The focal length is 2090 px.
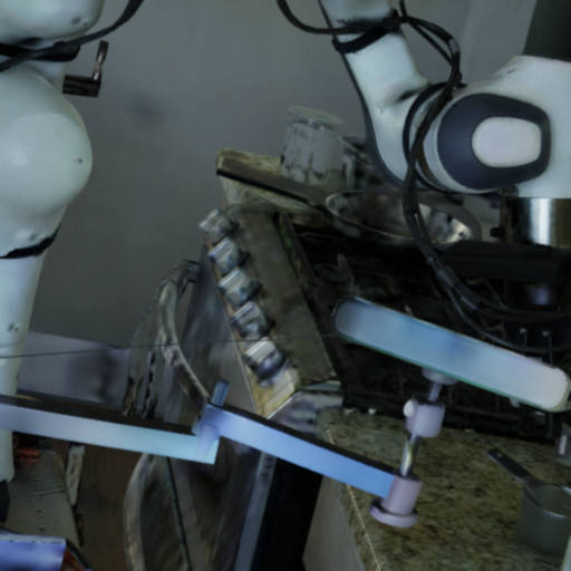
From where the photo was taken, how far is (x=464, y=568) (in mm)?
2013

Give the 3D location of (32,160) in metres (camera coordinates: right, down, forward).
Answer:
(-0.214, -0.106, 1.775)

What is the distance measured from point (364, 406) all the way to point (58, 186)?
68.0 centimetres

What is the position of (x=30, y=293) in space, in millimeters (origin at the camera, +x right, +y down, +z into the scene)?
(-234, 8, 1917)

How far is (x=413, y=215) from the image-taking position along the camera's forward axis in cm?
182.8

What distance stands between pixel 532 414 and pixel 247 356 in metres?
0.527

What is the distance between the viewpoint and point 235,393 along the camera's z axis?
2.590 m

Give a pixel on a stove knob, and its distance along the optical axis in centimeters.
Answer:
(234,289), 268.7 centimeters

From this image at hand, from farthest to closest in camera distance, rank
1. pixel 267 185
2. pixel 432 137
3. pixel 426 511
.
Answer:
pixel 267 185 → pixel 426 511 → pixel 432 137

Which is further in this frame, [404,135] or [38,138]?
[404,135]

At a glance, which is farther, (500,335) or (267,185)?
(267,185)

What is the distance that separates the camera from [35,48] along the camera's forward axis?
188.3cm

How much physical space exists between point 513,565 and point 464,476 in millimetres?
217

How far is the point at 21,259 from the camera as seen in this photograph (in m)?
1.878

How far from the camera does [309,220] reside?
3.061m

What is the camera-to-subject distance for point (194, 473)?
2785 mm

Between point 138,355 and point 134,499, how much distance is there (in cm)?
21.9

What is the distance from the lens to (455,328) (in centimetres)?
265.6

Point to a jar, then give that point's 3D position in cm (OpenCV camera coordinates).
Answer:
[300,134], at (2.4, -24.0, 331.8)
